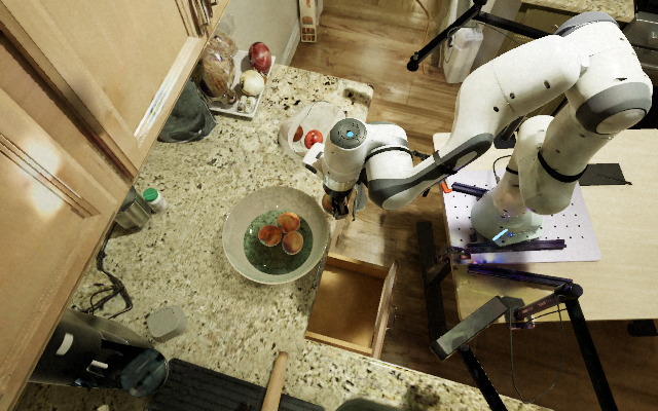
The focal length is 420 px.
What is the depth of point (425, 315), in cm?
204.3
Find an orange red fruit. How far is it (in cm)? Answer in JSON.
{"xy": [270, 238], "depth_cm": 116.5}
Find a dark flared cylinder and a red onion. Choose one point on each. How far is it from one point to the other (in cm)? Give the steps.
Dark flared cylinder: at (136, 378), depth ≈ 97.7 cm
Red onion: at (258, 54), depth ≈ 139.3 cm
Offset in the image plane ≈ 93.5 cm
Depth offset = 139.3 − 97.7 = 41.6 cm
Straight-line distance = √(offset in the image plane² + depth offset²) = √(93.5² + 41.6²) = 102.3 cm
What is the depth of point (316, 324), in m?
1.292
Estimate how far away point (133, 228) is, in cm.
120.7
